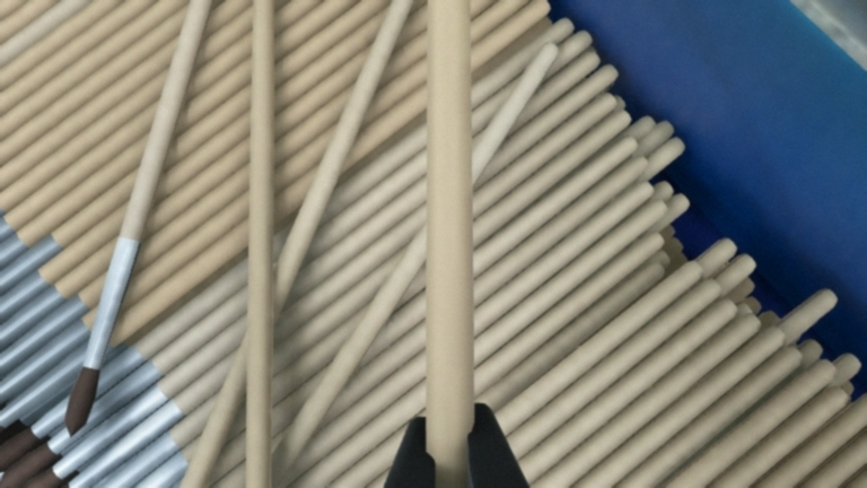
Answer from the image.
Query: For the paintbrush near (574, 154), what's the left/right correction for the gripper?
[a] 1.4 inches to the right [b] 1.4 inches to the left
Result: a
